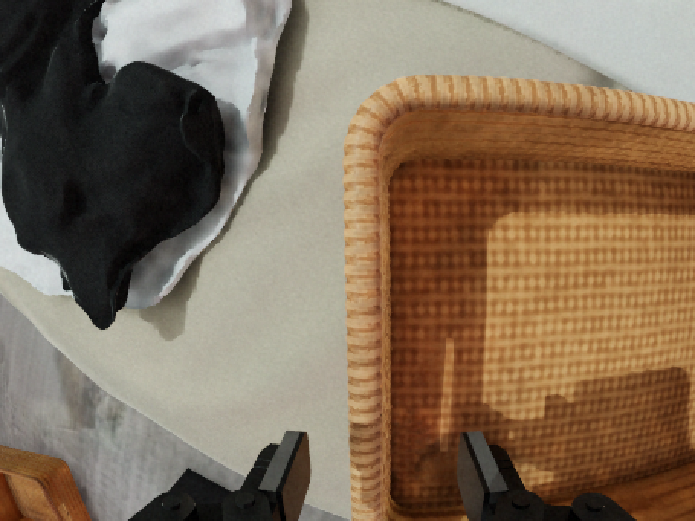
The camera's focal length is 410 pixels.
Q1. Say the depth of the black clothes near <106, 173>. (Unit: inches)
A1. 9.2 inches or so.

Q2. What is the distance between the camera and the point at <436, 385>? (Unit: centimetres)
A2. Close to 27.7 centimetres.

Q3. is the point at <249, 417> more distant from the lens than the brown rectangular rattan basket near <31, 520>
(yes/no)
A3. no

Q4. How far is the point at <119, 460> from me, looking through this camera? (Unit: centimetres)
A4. About 84.4 centimetres from the camera.

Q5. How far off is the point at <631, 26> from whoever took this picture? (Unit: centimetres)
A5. Roughly 23.6 centimetres.

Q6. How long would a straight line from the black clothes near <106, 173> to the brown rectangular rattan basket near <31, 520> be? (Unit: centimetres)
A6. I'd say 145.3 centimetres.

